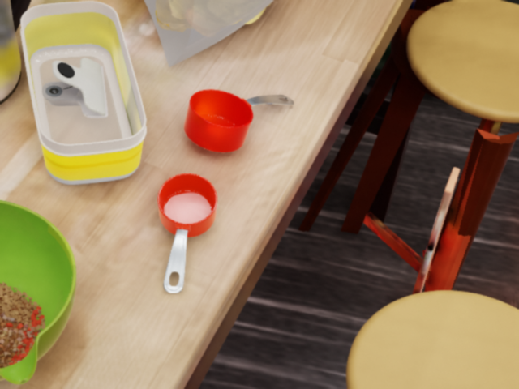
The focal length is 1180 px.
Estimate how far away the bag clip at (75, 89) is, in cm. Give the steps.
Physical size ≈ 7.1 cm
Edge pixels: (42, 93), (105, 86)
Size in pixels = √((105 - 42)² + (93 - 86)²) = 63 px
Distance = focal length × physical size / size in pixels = 1180 × 7.1 / 63 = 133.0 cm
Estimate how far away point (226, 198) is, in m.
1.268
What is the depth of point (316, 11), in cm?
151.1
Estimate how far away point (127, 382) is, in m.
1.094
